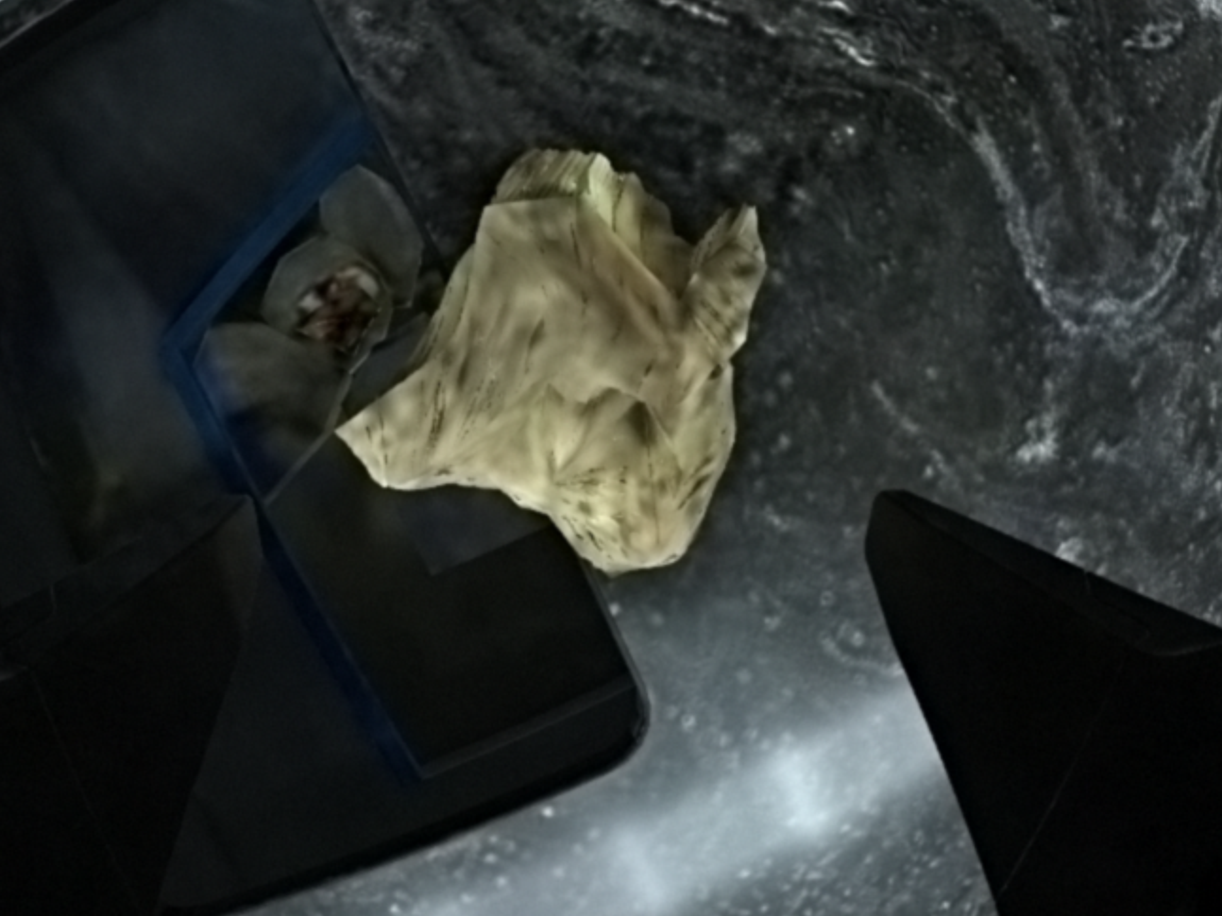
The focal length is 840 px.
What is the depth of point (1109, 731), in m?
0.060
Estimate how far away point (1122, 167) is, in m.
0.172
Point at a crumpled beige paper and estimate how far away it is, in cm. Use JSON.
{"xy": [590, 382], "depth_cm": 14.6}
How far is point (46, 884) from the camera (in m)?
0.060
